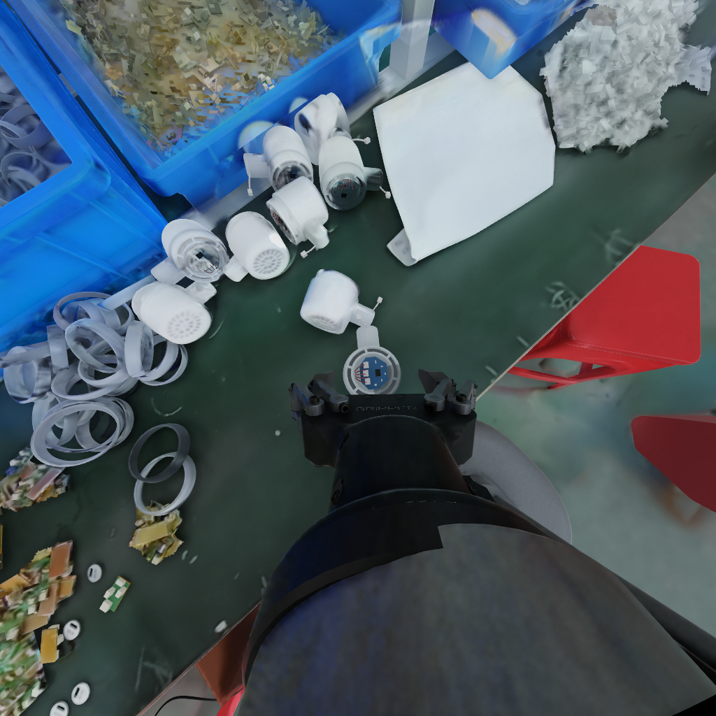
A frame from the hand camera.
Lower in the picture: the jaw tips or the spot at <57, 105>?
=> The jaw tips are lower in the picture.
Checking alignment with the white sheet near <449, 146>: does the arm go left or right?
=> That's right.
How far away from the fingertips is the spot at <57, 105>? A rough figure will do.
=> 39 cm.
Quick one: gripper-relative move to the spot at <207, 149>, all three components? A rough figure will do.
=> Head 19 cm left, 23 cm up and 7 cm forward.
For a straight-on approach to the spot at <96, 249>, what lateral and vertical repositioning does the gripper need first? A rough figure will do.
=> 32 cm left and 13 cm up should do it.
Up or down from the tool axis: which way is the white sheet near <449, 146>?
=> In the gripper's frame, the vertical direction toward the white sheet near <449, 146> is up.
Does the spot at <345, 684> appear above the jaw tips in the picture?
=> No.
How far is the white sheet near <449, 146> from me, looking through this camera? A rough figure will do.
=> Roughly 33 cm.
